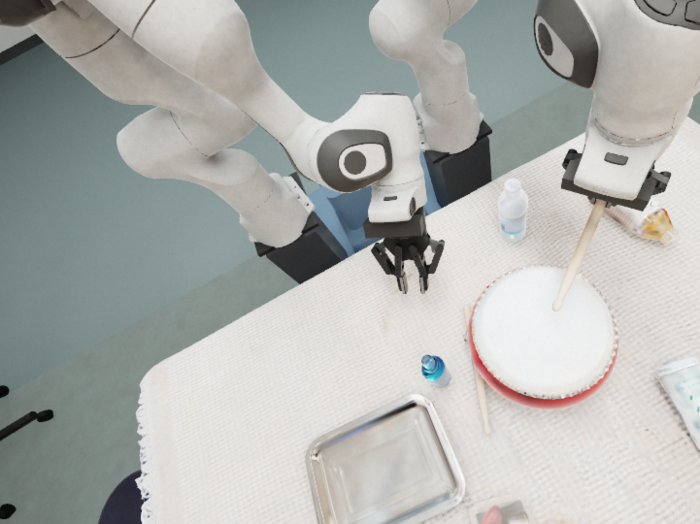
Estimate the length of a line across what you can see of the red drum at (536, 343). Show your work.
Physical span ≈ 23.2 cm
Edge pixels: (492, 388), (595, 285)
Apparent span = sqrt((595 - 492)^2 + (388 - 285)^2) = 146 px
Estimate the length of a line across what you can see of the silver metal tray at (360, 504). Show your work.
Physical span ≈ 26.0 cm
Edge pixels: (313, 505), (450, 443)
Apparent span = sqrt((450 - 313)^2 + (505 - 443)^2) = 150 px
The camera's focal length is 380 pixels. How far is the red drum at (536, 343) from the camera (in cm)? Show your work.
Distance from the camera = focal length * physical span / apparent span = 380 * 23.2 / 146 = 60.4 cm
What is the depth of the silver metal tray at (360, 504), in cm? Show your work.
Distance from the camera = focal length * physical span / apparent span = 380 * 26.0 / 150 = 65.9 cm
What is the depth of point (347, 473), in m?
0.687
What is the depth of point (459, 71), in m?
0.793
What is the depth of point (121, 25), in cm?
38.6
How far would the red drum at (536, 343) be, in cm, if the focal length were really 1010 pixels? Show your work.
Distance from the camera = focal length * physical span / apparent span = 1010 * 23.2 / 146 = 160.5 cm
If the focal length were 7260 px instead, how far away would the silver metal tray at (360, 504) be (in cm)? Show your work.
Distance from the camera = focal length * physical span / apparent span = 7260 * 26.0 / 150 = 1258.4 cm
